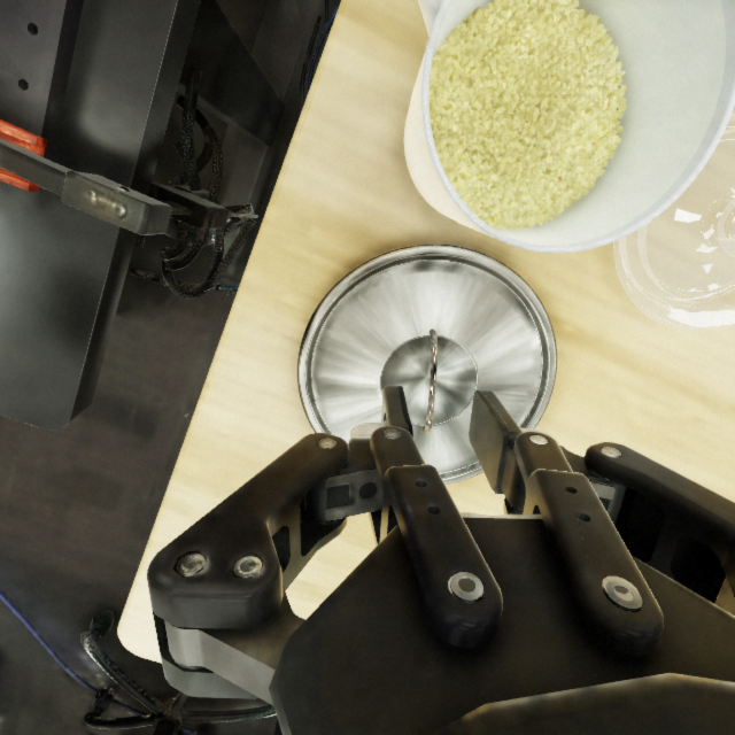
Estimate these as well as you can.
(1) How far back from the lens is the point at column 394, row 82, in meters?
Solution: approximately 0.168 meters
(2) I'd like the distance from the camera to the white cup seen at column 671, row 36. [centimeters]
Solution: approximately 11.2 centimeters
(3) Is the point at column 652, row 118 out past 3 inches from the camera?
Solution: yes
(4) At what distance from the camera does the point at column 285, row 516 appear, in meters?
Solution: approximately 0.098 meters
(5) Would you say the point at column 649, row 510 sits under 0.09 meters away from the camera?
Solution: no
